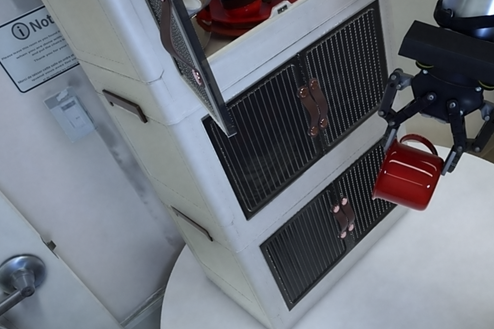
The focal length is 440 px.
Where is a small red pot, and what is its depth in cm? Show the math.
Position in the image: (252, 7)
Endpoints: (231, 16), (260, 5)
Size in pixels = √((260 - 231)² + (16 - 5)²) = 31 px
True size ≈ 5.5 cm
Depth = focal length × true size / size in pixels = 440 × 5.5 / 31 = 78.1 cm
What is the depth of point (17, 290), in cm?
86.0
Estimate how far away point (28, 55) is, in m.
0.90
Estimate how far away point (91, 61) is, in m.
0.68
